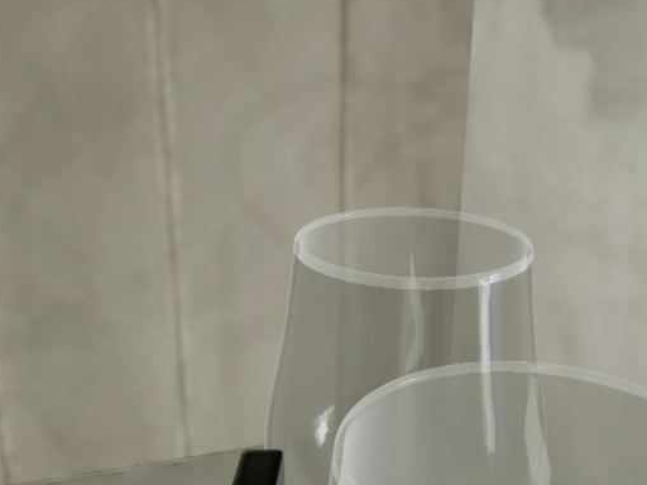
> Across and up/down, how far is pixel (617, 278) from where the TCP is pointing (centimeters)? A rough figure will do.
5 centimetres right, 2 centimetres up
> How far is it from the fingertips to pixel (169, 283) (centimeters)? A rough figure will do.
~18 centimetres
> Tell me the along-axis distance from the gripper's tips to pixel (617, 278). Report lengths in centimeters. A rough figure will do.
~9 centimetres
